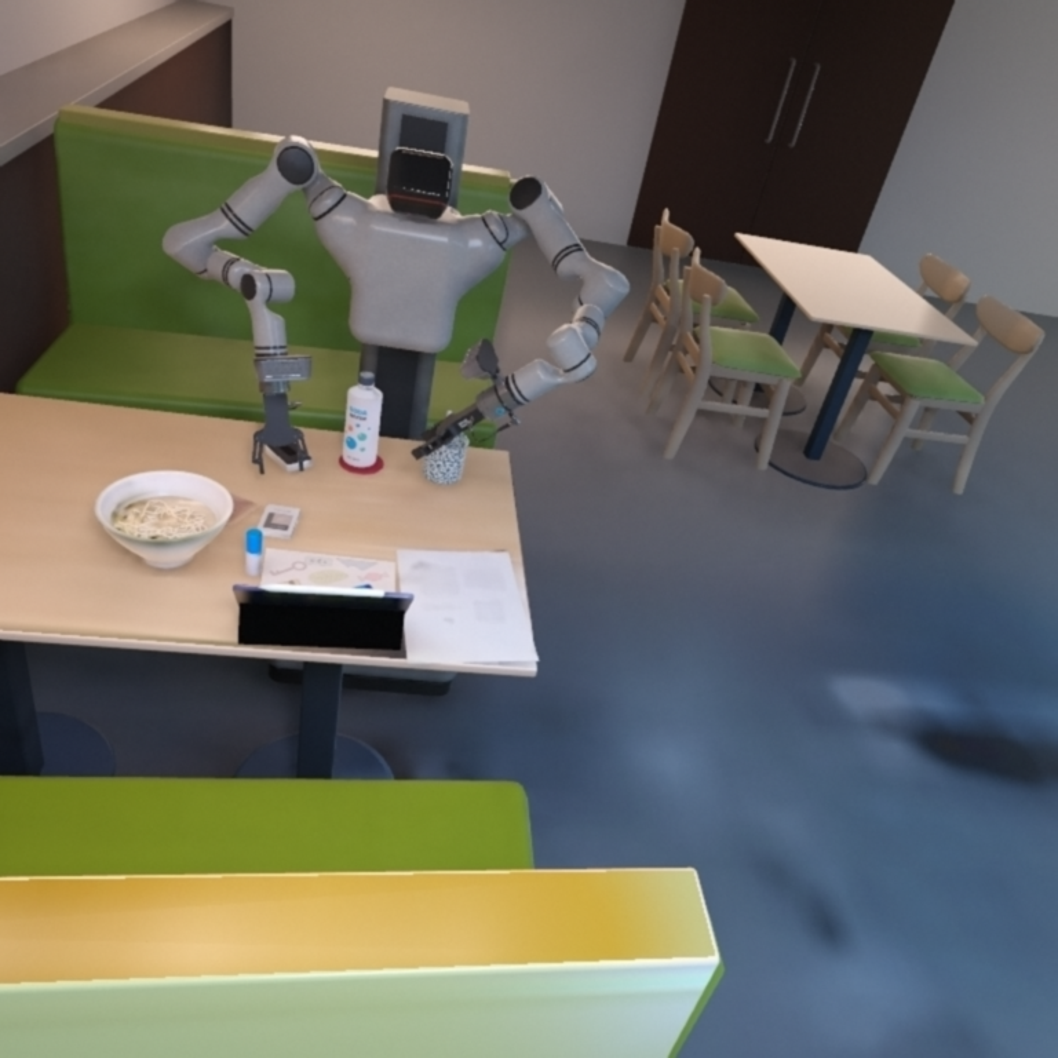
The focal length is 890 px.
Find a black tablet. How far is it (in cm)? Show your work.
Pixel: (303, 624)
Endpoints: (238, 614), (403, 622)
Span in the image = sqrt((403 - 238)^2 + (622 - 614)^2) = 165 px
Physical span ≈ 24.5 cm
Distance from the camera = focal length * physical span / span in the image = 890 * 24.5 / 165 = 132.2 cm
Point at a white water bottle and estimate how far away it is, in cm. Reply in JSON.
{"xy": [356, 430], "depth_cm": 175.9}
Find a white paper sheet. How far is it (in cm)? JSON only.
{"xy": [486, 626], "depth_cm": 147.7}
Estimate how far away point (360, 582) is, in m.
1.51
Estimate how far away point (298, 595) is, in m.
1.27
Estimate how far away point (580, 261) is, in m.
1.64
